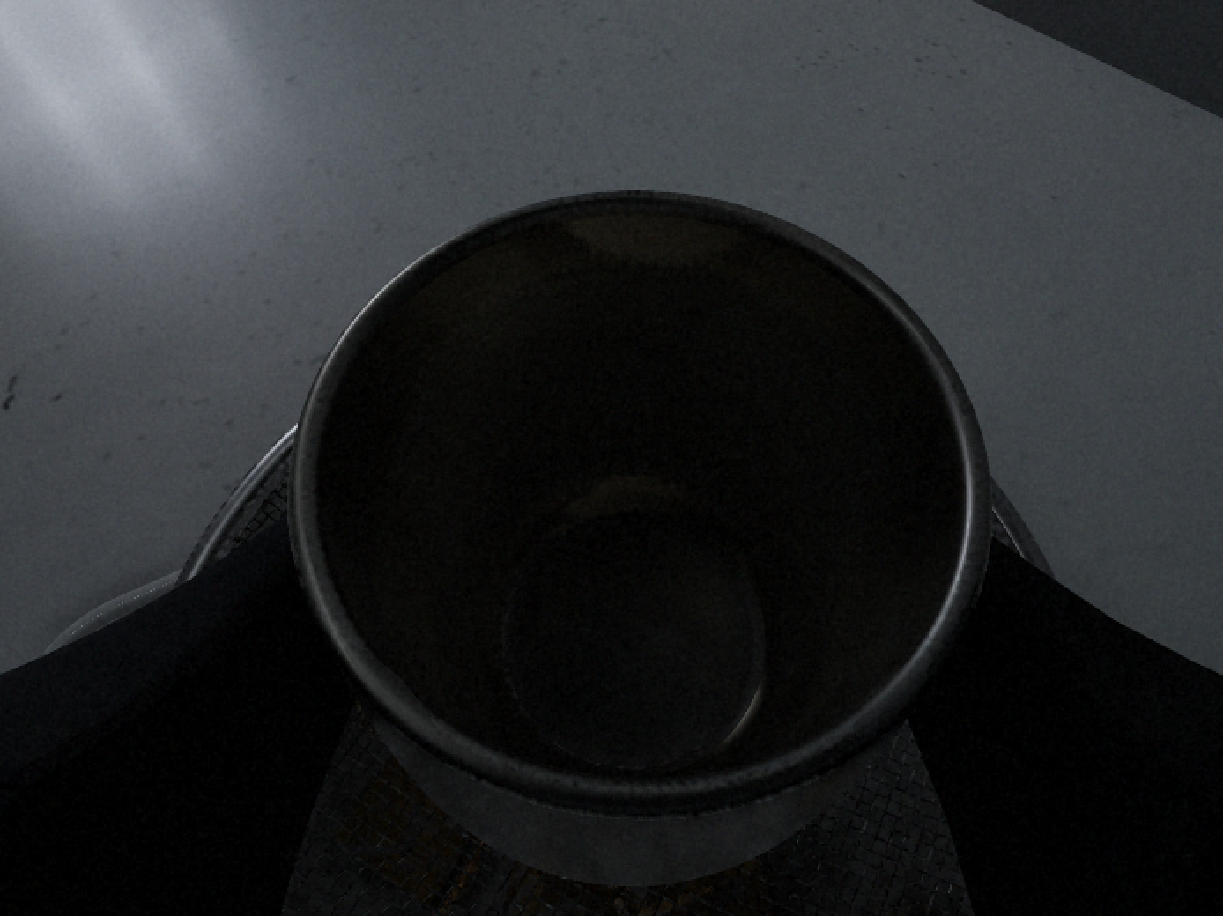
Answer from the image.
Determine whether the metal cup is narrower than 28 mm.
no
